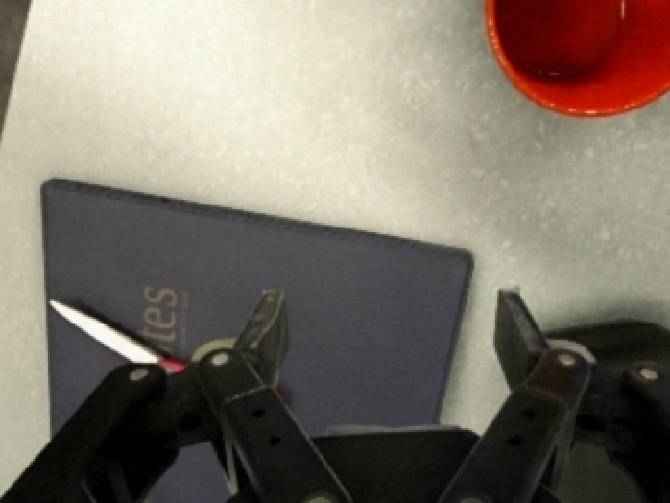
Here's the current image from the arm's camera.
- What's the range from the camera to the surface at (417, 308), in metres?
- approximately 0.313 m
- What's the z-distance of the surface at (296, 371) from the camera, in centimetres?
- approximately 34.3 cm
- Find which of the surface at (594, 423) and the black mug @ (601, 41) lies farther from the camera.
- the black mug @ (601, 41)
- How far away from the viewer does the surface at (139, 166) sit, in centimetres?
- approximately 32.6 cm
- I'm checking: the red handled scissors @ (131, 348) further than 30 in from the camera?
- nope
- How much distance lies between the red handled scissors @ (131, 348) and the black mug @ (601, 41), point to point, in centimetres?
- approximately 35.2 cm
